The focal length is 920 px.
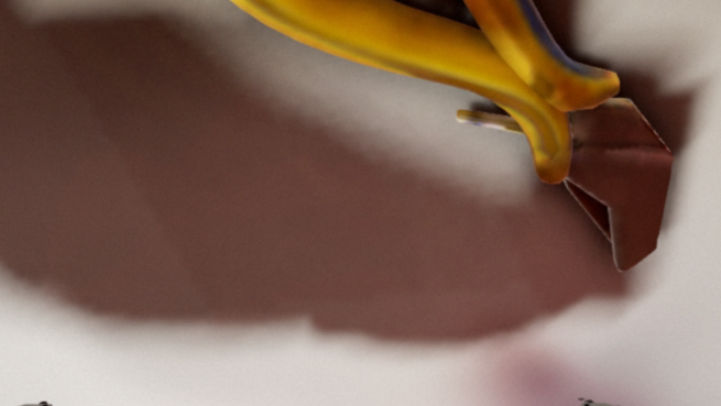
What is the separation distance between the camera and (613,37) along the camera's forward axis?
0.527ft

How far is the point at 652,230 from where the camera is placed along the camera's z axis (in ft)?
0.557

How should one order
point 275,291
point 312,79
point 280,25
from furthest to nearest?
point 275,291 > point 312,79 > point 280,25

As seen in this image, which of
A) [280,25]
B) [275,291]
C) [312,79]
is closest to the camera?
[280,25]

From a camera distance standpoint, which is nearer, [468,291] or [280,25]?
[280,25]

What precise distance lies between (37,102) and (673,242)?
124mm

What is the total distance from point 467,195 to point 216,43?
0.055m

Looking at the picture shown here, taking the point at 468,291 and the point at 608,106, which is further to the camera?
the point at 468,291

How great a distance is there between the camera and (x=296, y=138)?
17.0 cm

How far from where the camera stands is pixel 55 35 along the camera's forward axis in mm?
160

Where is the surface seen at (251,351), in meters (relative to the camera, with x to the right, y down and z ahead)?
(-0.023, 0.032, 0.194)

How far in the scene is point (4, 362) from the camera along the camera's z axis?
0.195 m

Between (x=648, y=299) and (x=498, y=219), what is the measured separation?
0.124ft

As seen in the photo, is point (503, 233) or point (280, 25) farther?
point (503, 233)

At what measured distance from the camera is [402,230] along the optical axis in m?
0.180

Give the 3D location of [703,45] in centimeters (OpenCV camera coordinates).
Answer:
(6.1, -2.8, 16.1)

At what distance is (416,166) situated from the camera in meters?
0.173

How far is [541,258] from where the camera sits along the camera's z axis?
183 millimetres

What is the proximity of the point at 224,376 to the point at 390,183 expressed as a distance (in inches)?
2.32

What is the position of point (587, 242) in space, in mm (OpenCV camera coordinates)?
(45, 8, 181)

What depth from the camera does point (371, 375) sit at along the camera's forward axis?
19.7 cm

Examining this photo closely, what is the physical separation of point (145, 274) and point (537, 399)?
8.9cm

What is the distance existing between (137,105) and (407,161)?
0.051m
